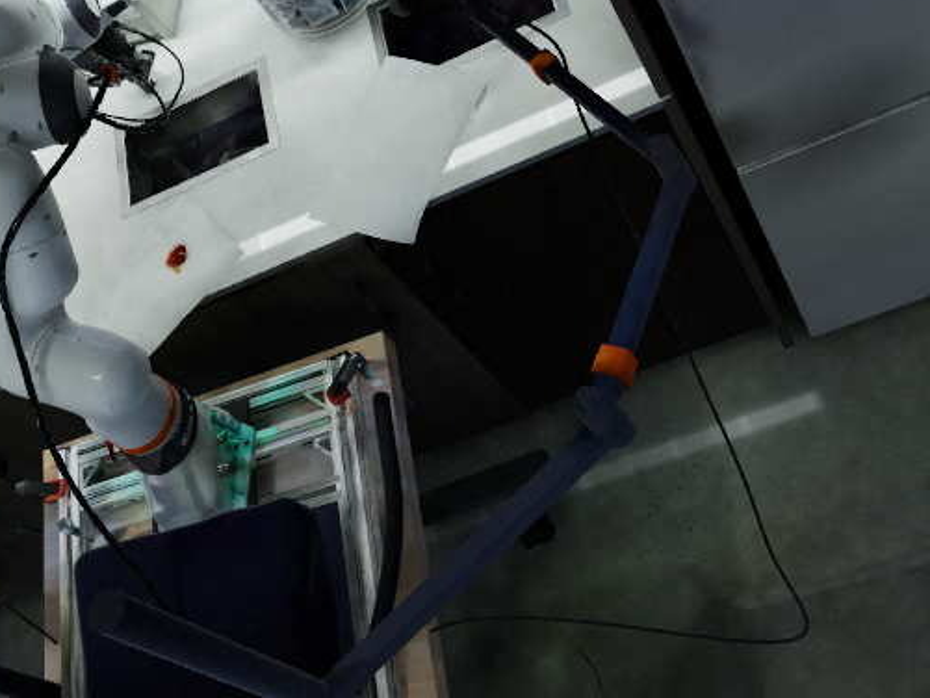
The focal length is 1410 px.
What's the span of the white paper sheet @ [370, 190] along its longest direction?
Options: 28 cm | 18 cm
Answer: 28 cm
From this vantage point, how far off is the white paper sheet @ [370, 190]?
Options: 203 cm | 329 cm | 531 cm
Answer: 203 cm
